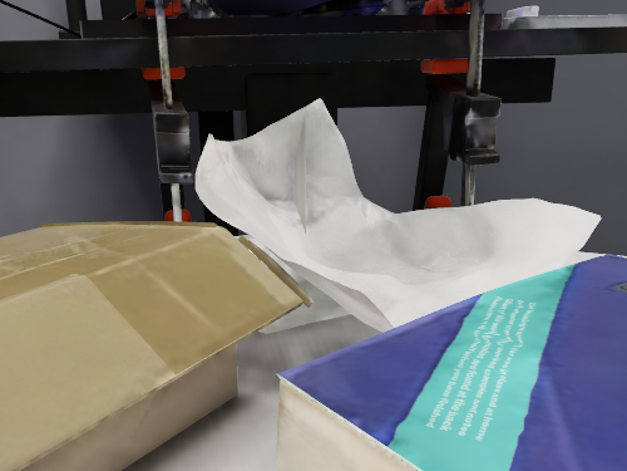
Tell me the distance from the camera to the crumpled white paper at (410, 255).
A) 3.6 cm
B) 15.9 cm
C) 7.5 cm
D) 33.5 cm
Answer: D
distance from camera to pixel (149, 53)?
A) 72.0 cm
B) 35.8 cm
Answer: B
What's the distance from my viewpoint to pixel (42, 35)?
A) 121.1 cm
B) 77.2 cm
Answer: A
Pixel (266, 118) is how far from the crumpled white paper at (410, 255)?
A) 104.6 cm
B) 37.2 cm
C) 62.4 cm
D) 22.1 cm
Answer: D
